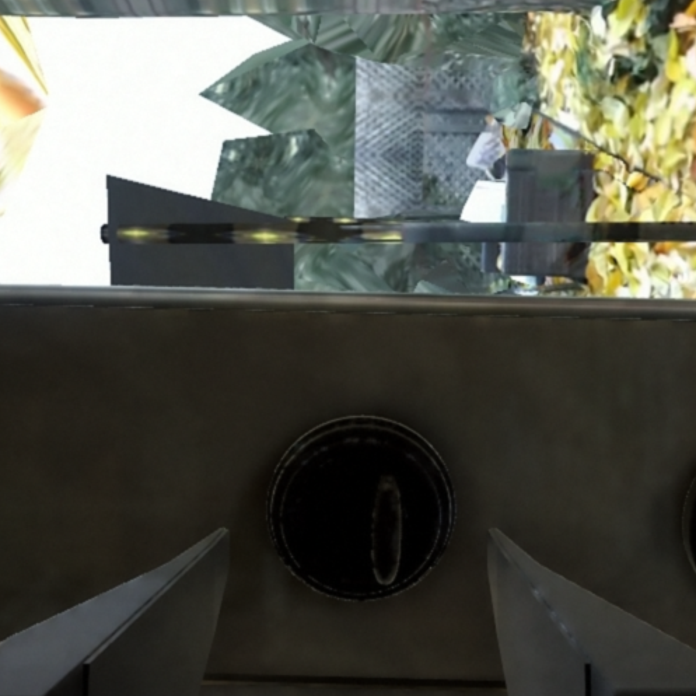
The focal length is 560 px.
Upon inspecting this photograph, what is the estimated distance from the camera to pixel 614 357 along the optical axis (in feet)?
0.58

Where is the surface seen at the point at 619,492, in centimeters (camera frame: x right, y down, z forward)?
(9.2, 4.8, 18.7)

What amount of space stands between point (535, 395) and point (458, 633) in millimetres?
89

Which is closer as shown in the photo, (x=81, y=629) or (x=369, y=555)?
(x=81, y=629)

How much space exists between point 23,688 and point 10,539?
135mm

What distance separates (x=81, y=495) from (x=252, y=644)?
0.259 ft

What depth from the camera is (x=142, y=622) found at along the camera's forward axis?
0.12 m

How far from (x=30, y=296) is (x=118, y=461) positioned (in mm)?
62

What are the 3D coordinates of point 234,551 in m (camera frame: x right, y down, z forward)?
(-0.038, 0.069, 0.201)

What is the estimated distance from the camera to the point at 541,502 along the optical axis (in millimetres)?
189

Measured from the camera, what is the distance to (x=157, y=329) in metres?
0.19

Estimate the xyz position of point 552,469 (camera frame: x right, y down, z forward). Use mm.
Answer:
(69, 41, 187)

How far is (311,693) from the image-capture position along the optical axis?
20.8 centimetres

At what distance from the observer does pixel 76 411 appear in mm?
196

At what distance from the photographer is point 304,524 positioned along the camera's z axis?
186 mm

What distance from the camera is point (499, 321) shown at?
17.9 cm

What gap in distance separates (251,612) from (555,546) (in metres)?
0.11

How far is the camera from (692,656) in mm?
92

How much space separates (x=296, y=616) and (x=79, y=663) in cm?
11.8

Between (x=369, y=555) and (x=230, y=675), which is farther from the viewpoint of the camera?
(x=230, y=675)

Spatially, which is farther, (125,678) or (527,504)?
(527,504)

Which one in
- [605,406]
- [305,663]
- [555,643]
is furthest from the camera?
[305,663]

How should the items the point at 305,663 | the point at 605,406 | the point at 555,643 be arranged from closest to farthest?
the point at 555,643
the point at 605,406
the point at 305,663
